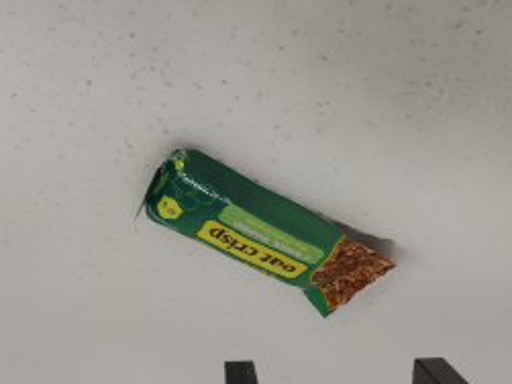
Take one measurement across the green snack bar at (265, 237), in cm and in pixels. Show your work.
Real size ≈ 12.8 cm
Endpoints: (153, 177), (366, 291)
Apparent size = √((366 − 153)² + (291 − 177)²) = 242 px
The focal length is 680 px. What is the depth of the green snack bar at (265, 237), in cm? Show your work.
Distance from the camera = focal length × real size ÷ apparent size = 680 × 12.8 ÷ 242 = 36.0 cm
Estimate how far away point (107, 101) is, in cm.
31.5
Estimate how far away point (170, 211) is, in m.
0.332
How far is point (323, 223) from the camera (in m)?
0.344
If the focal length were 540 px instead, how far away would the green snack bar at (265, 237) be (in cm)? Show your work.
Distance from the camera = focal length × real size ÷ apparent size = 540 × 12.8 ÷ 242 = 28.6 cm
